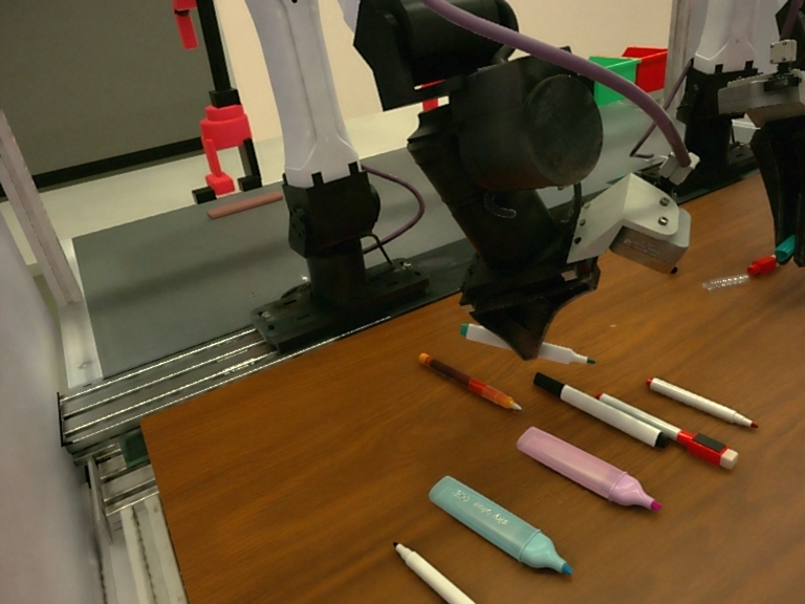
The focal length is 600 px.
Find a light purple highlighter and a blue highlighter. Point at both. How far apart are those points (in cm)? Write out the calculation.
Light purple highlighter: pixel (541, 443), depth ≈ 45.3 cm
Blue highlighter: pixel (530, 542), depth ≈ 37.9 cm
Offset across the image ≈ 5.1 cm
Depth offset = 45.3 − 37.9 = 7.4 cm
Straight-line distance = √(offset across the image² + depth offset²) = √(5.1² + 7.4²) = 9.0 cm
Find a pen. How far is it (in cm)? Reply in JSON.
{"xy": [445, 369], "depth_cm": 55.8}
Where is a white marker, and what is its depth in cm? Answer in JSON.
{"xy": [566, 358], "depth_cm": 48.5}
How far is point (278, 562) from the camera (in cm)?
40.5
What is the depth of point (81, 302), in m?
0.783
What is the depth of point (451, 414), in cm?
51.5
